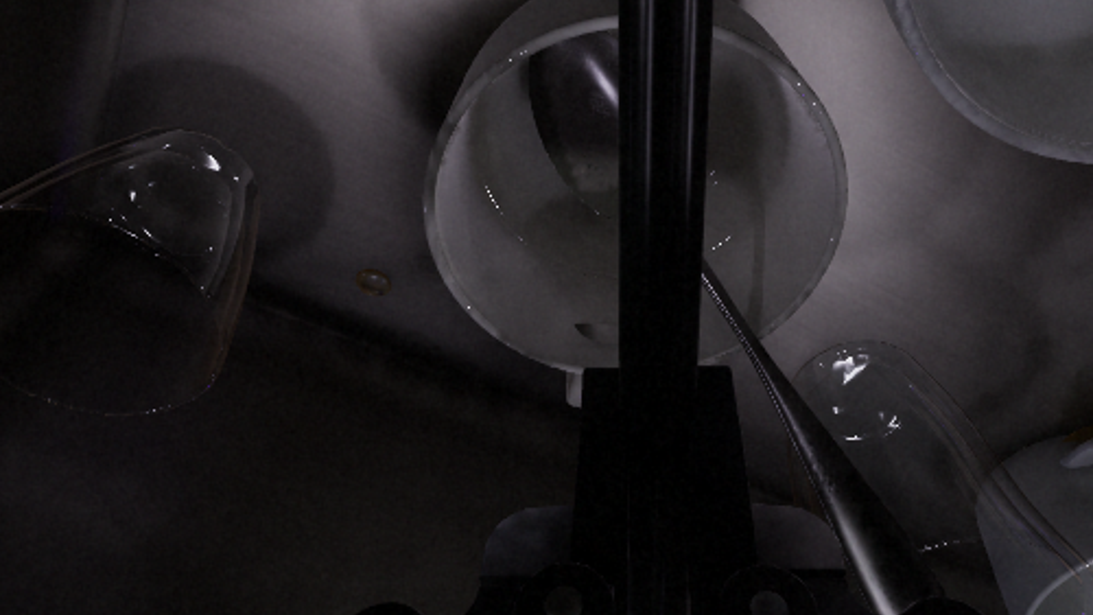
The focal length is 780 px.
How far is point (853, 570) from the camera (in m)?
0.218
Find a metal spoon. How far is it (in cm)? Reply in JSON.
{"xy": [892, 563], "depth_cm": 21.4}
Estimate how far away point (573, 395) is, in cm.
24.6
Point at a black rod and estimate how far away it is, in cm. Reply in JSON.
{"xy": [645, 33], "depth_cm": 8.0}
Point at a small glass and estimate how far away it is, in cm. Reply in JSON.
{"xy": [162, 272], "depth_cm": 27.1}
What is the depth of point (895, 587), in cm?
21.3
